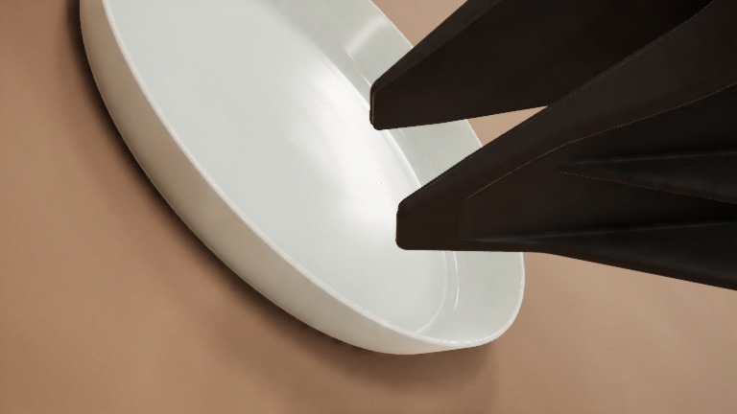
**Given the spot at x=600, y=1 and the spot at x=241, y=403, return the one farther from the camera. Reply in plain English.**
Of the spot at x=600, y=1 and the spot at x=241, y=403, the camera is farther from the spot at x=241, y=403.

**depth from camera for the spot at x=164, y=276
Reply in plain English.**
The spot at x=164, y=276 lies at roughly 18.7 inches from the camera.

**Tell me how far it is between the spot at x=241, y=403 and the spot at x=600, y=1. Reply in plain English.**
The segment joining the spot at x=241, y=403 and the spot at x=600, y=1 has a length of 6.8 inches.

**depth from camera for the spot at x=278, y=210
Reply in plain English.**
Along the camera's viewing axis, the spot at x=278, y=210 is 21.2 inches out.

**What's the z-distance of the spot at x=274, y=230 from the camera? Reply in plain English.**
In camera coordinates, the spot at x=274, y=230 has a depth of 20.9 inches.

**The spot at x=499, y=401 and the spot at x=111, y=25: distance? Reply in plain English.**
Going straight from the spot at x=499, y=401 to the spot at x=111, y=25 covers 7.1 inches.

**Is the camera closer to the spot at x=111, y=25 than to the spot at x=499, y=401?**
yes

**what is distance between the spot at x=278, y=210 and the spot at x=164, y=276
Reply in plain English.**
The spot at x=278, y=210 and the spot at x=164, y=276 sit about 2.8 inches from each other.

